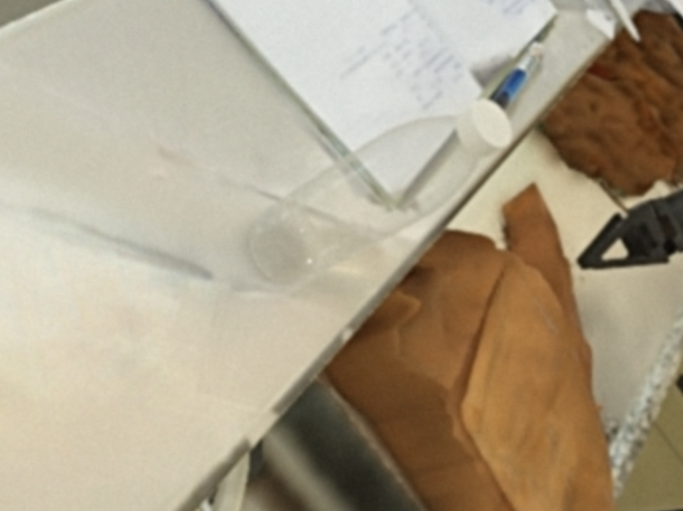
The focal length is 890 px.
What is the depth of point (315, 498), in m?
0.988
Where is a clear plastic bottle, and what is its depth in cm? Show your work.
Location: (348, 216)
Edge pixels: (339, 160), (385, 240)
Apparent size = √((385 - 339)² + (240 - 160)²) = 92 px
Real size ≈ 5.9 cm
Depth = focal length × real size / apparent size = 890 × 5.9 / 92 = 57.1 cm
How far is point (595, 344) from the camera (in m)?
1.213
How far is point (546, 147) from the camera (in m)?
1.321
